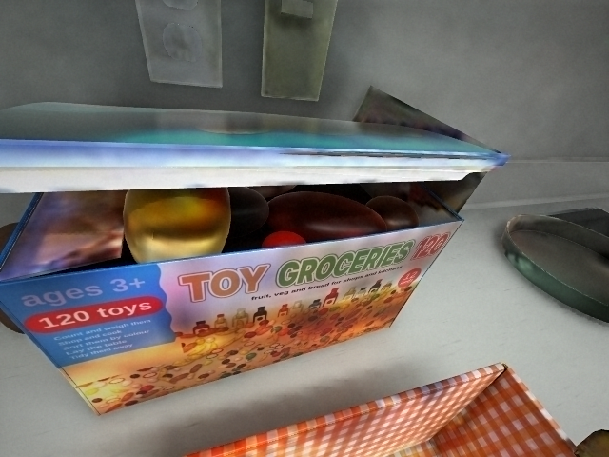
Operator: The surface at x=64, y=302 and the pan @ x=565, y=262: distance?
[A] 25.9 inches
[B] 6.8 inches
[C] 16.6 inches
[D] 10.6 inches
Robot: A
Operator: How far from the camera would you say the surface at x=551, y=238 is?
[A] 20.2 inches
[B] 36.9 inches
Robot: A
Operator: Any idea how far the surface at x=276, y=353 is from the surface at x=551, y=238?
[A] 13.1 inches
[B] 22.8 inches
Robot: B
